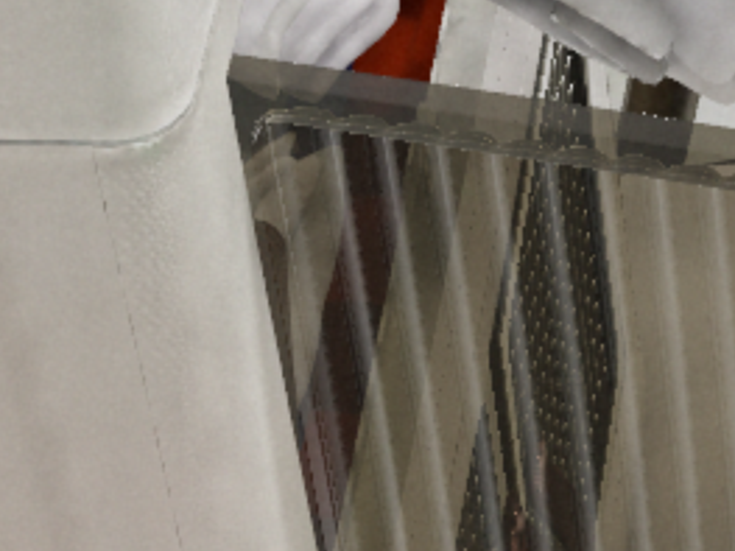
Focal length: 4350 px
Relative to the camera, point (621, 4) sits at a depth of 1.077 m.
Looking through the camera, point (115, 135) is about 0.833 m away.
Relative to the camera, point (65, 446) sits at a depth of 0.896 m.
